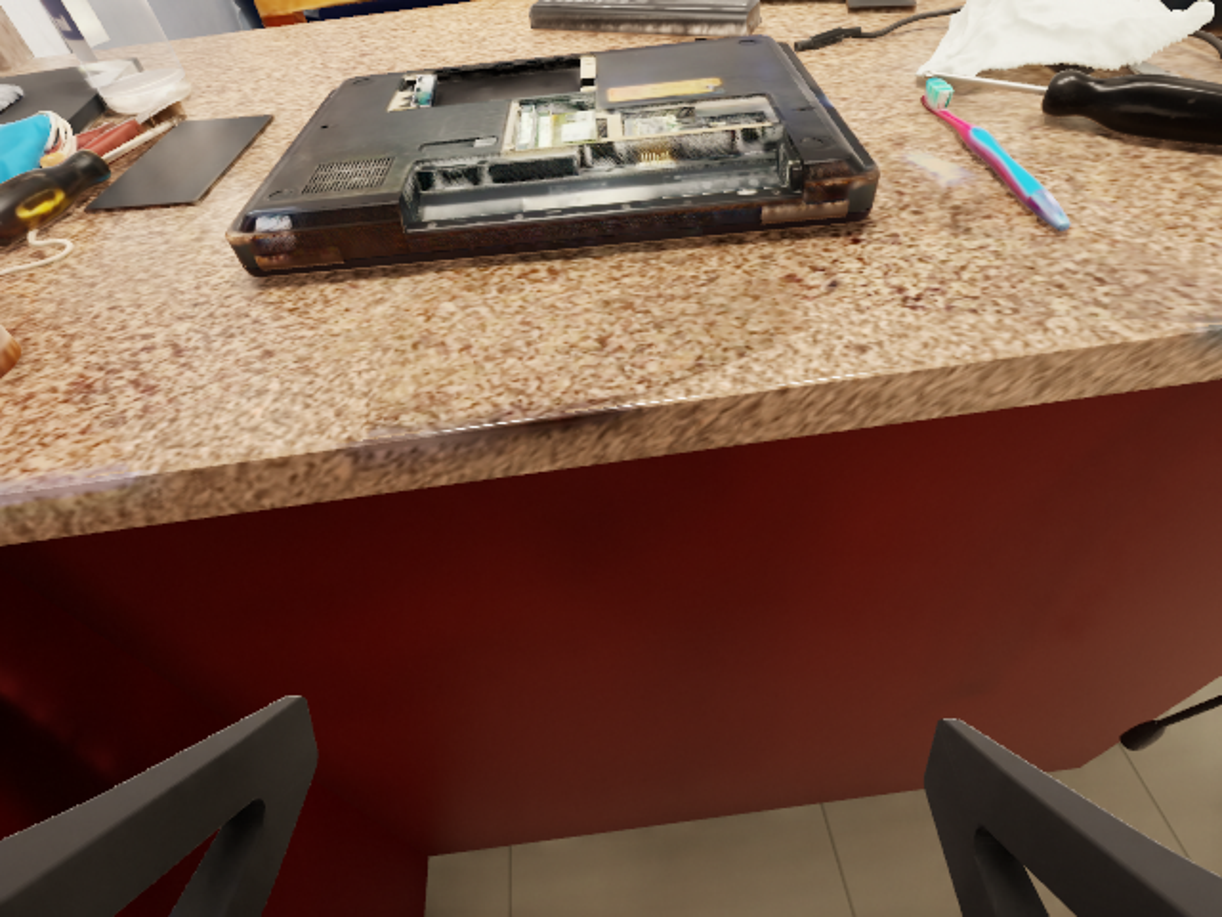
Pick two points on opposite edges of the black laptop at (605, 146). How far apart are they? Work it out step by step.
Physical size ≈ 32.6 cm
Opposite edges: (265, 178), (847, 125)
Size in pixels = √((847 - 265)² + (178 - 125)²) = 584 px
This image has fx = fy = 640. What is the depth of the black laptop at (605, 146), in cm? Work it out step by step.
Distance = focal length × physical size / size in pixels = 640 × 32.6 / 584 = 35.7 cm
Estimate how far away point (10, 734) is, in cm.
34.8
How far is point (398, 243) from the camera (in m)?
0.342
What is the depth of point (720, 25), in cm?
55.0
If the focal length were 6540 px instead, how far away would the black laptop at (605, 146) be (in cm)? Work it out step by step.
Distance = focal length × physical size / size in pixels = 6540 × 32.6 / 584 = 365.1 cm
